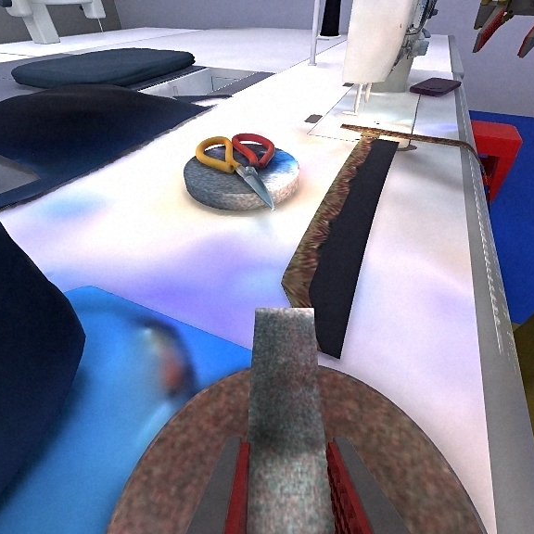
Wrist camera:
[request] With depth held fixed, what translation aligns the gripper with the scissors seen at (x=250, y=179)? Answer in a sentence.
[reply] Aiming the tool tip at the scissors seen at (x=250, y=179) without moving forward requires 2.8 centimeters left and 18.8 centimeters up.
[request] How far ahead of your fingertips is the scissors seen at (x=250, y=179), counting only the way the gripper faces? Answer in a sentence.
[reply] The along-axis distance from the fingertips to the scissors seen at (x=250, y=179) works out to 22.0 centimeters.
